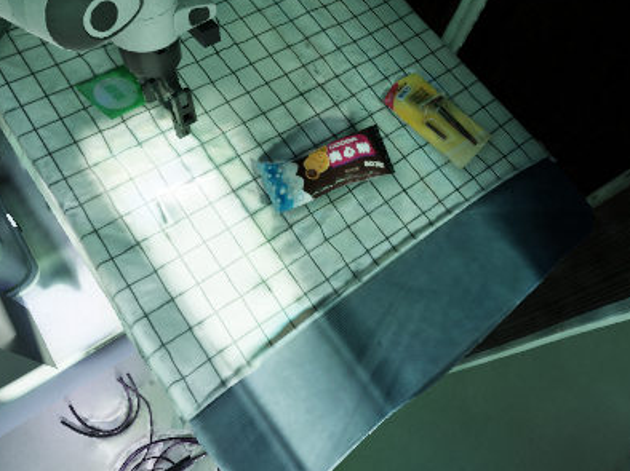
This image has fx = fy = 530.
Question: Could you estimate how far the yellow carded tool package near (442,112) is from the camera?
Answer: around 877 millimeters

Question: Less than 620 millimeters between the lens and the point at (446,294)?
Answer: no

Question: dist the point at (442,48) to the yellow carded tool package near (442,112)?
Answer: around 159 millimeters

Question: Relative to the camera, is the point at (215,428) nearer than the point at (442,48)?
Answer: yes

